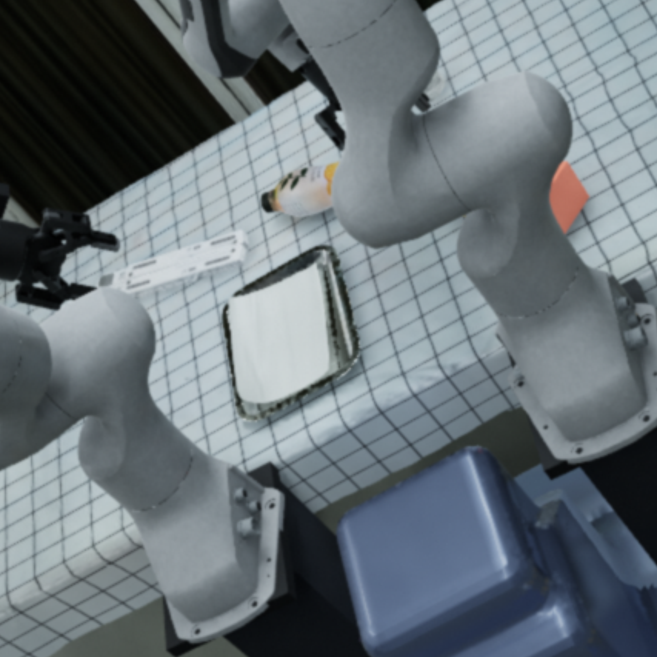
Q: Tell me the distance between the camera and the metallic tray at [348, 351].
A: It's roughly 6.6 feet from the lens.
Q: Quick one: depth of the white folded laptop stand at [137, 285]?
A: Roughly 7.6 feet.
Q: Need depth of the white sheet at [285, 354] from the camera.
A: 6.8 feet or so.
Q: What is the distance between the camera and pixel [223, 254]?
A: Maybe 7.4 feet.
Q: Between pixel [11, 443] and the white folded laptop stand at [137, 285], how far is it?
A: Somewhere around 2.3 feet.
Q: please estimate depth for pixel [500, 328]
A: Roughly 5.7 feet from the viewpoint.
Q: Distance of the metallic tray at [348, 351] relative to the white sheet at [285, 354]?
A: roughly 0.3 feet
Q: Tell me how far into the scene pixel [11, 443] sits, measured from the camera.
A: Roughly 5.4 feet from the viewpoint.
